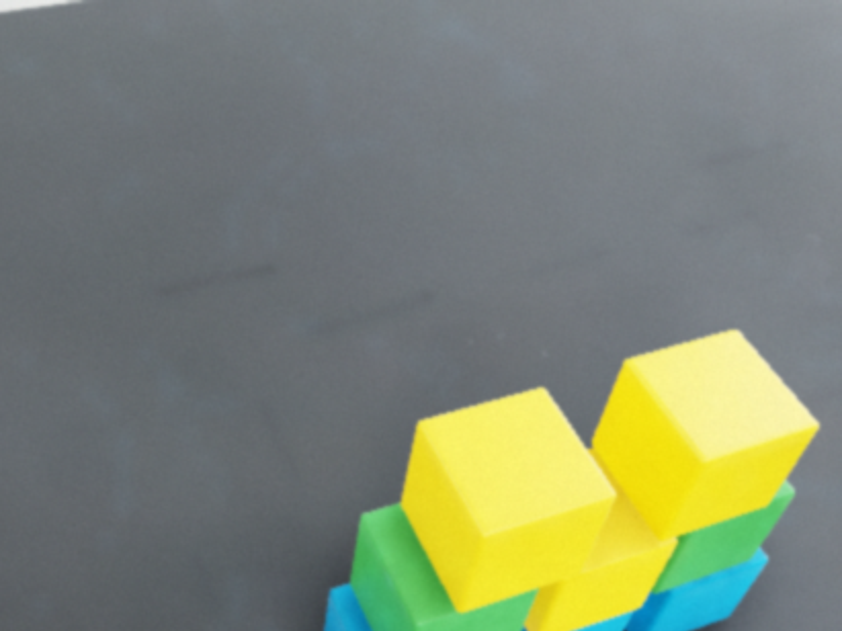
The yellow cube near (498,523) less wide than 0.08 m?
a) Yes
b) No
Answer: a
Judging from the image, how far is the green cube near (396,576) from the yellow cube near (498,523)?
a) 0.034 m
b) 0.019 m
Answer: a
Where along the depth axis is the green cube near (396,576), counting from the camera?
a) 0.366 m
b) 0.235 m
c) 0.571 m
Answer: b
